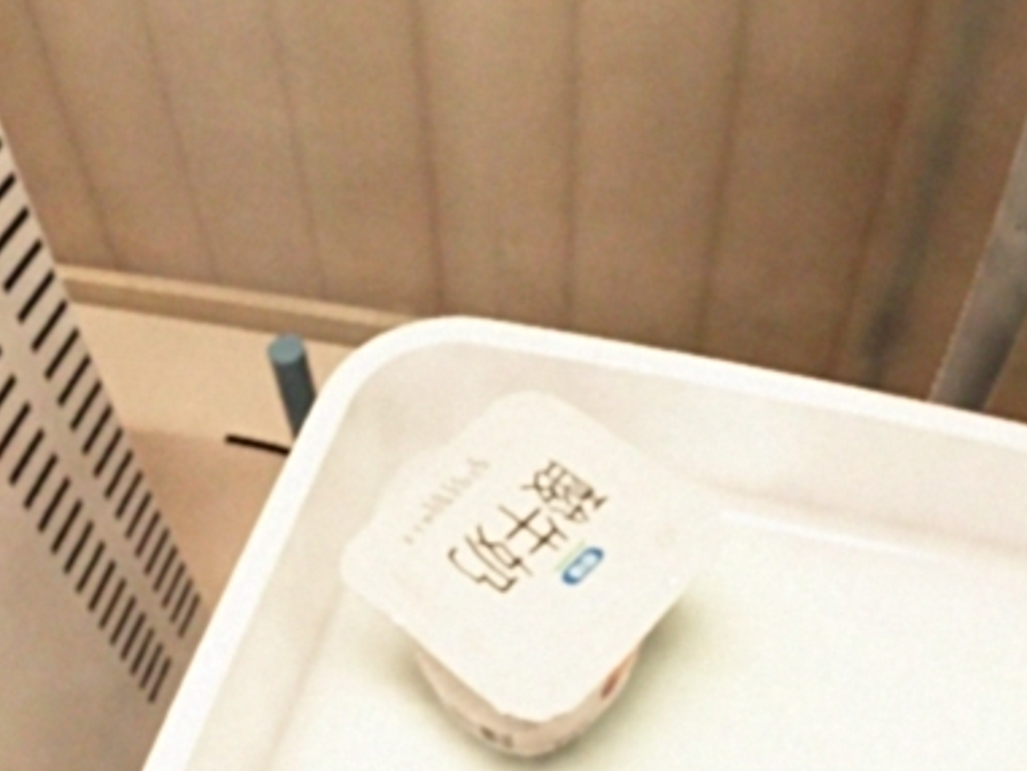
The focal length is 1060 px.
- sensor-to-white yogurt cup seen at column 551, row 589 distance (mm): 215
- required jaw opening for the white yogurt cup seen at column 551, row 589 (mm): 69
